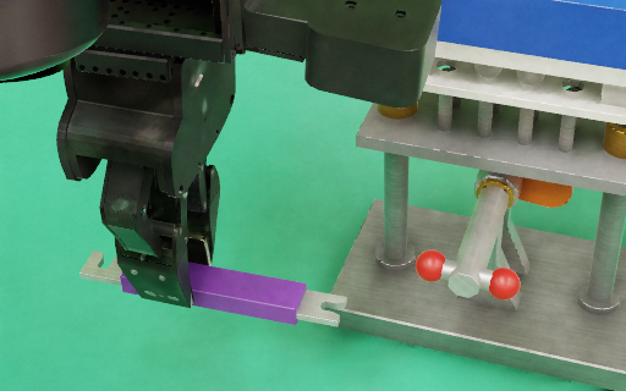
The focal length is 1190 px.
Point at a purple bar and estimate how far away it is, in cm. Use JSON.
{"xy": [291, 296], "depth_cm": 59.0}
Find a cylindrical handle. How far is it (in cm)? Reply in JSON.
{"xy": [484, 215], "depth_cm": 60.1}
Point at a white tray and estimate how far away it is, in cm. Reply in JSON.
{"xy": [555, 99], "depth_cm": 57.1}
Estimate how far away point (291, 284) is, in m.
0.596
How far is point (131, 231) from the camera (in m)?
0.529
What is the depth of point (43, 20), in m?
0.373
